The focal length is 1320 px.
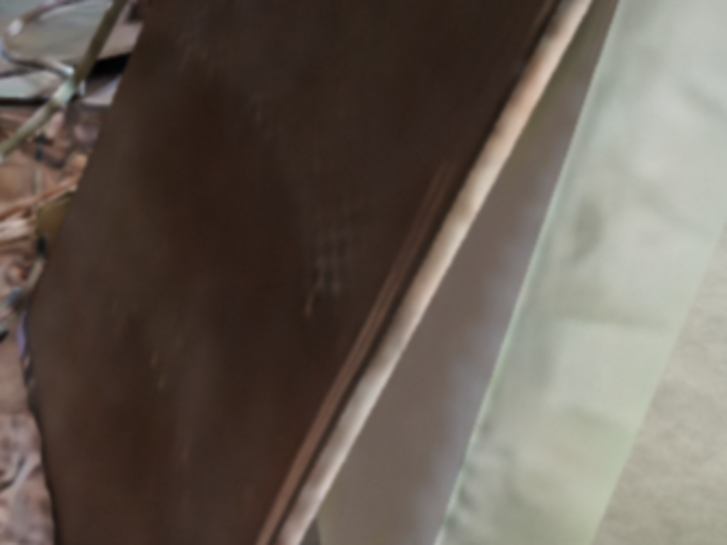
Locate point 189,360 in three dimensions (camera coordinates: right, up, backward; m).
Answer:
(-0.074, -0.037, -0.553)

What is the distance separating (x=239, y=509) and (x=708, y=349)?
770mm

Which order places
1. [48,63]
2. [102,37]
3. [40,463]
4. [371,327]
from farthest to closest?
[48,63], [102,37], [40,463], [371,327]

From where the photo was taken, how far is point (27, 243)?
0.945 meters

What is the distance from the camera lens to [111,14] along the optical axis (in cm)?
78.2

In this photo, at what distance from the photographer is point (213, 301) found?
548mm

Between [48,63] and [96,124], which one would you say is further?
[48,63]

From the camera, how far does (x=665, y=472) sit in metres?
0.990

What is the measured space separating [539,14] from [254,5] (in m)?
0.243

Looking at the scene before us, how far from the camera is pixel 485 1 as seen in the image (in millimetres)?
418

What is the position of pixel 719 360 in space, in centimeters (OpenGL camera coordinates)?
(30.4, -7.5, -114.5)

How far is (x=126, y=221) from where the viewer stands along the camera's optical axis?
684mm

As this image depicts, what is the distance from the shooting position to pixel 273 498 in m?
0.450

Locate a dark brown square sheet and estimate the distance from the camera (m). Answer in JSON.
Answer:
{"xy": [362, 57], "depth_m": 0.486}

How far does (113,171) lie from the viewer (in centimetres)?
73.1

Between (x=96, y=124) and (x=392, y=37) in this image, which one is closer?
(x=392, y=37)

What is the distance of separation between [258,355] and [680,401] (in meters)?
0.662

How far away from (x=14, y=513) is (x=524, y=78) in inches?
15.47
